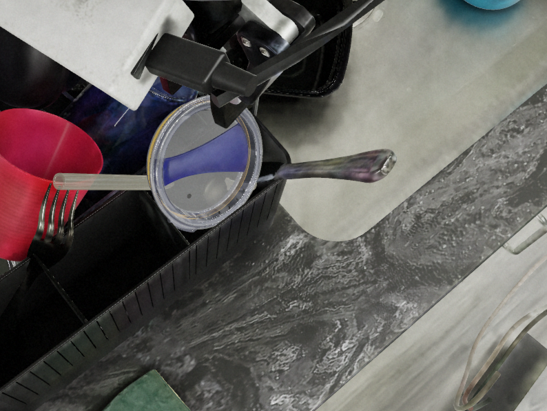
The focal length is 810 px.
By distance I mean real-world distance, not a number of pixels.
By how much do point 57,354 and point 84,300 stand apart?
105 mm

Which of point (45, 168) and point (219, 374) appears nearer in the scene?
point (45, 168)

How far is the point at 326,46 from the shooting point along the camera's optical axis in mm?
934

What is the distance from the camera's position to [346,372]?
673 millimetres

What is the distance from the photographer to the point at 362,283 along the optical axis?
69.9cm

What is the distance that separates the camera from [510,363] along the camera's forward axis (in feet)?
4.859

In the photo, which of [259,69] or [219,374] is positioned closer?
[259,69]

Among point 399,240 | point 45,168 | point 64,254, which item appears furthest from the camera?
point 399,240

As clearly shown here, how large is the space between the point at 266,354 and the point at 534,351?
96.4 cm

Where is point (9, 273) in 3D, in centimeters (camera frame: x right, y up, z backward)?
(-16.8, -4.3, -51.8)

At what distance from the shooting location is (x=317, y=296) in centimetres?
69.2

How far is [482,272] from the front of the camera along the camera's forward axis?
1.624 m

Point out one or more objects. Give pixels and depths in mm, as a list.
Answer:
- drinking straw [122,182]: 516 mm
- utensil caddy [55,338]: 606 mm

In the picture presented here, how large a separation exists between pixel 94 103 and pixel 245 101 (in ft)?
0.635

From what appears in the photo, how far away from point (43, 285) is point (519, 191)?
0.425 metres

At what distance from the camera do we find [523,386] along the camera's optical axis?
4.818ft

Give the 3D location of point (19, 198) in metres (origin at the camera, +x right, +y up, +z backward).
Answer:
(-0.160, 0.005, -0.512)

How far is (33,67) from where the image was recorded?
538 millimetres
